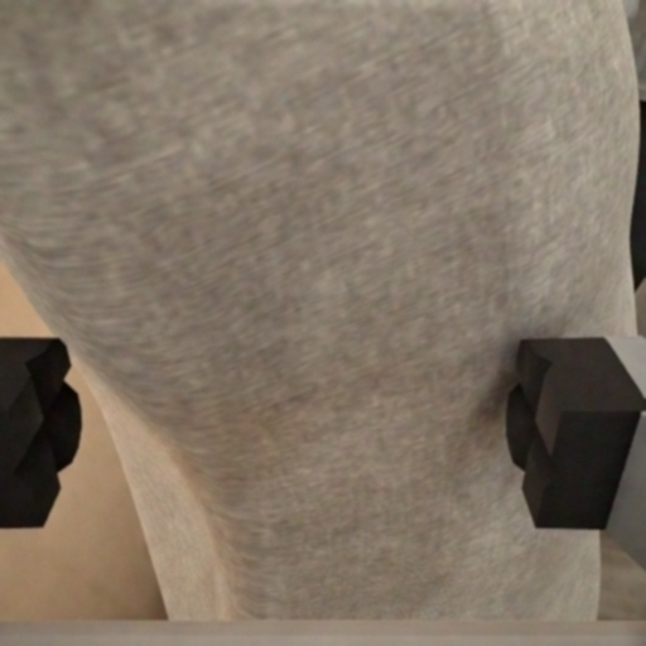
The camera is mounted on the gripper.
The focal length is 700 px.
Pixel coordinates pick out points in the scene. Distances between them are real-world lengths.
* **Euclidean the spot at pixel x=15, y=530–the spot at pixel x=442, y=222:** 283mm
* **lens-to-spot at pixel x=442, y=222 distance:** 71mm
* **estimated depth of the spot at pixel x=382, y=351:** 80mm
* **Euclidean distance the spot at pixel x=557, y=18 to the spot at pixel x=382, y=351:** 39mm
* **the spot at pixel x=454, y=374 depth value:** 87mm
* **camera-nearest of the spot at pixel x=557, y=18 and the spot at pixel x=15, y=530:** the spot at pixel x=557, y=18
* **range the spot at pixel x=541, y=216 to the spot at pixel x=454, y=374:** 22mm
